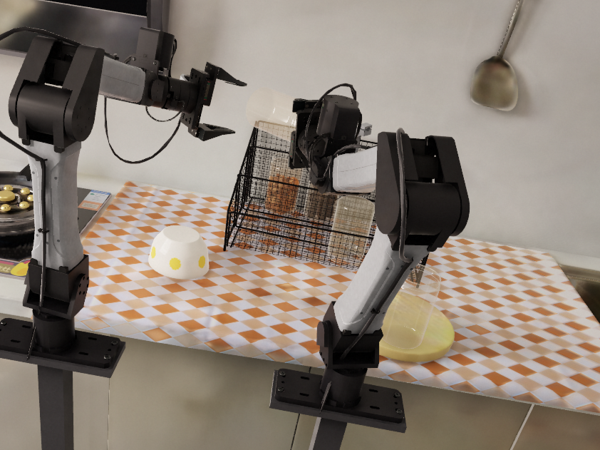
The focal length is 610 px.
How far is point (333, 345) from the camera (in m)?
0.904
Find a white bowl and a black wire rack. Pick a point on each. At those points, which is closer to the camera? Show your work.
White bowl: pixel (180, 247), depth ≈ 120.2 cm
Black wire rack: pixel (249, 151), depth ≈ 143.1 cm
Comparison: 120.2 < 143.1
Answer: white bowl
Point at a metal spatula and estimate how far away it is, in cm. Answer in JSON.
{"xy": [504, 90], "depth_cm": 139.3}
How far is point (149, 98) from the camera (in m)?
1.022
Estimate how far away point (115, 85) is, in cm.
91.0
